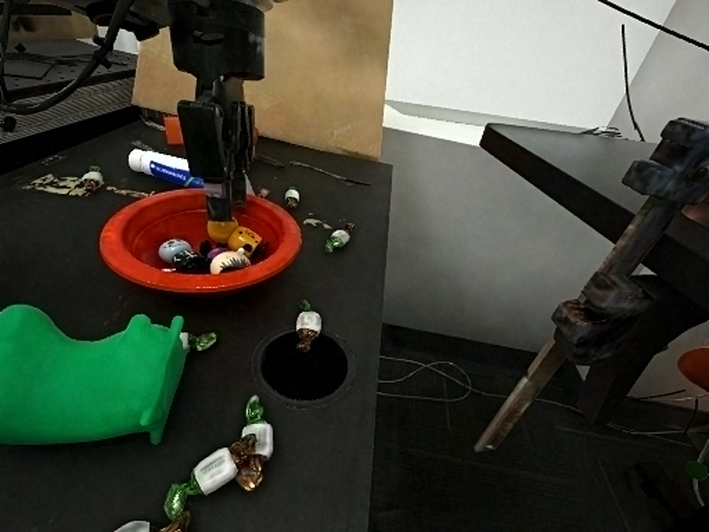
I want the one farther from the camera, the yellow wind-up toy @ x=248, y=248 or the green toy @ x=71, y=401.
The yellow wind-up toy is further away.
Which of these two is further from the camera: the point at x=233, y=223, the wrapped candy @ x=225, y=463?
I'd go with the point at x=233, y=223.
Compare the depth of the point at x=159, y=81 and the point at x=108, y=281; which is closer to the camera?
That's the point at x=108, y=281.
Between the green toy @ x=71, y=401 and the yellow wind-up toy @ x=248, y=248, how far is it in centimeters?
Around 19.5 centimeters.
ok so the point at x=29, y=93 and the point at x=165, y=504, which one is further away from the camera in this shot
The more distant is the point at x=29, y=93.
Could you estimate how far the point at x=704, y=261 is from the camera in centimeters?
Around 16.1 centimeters.
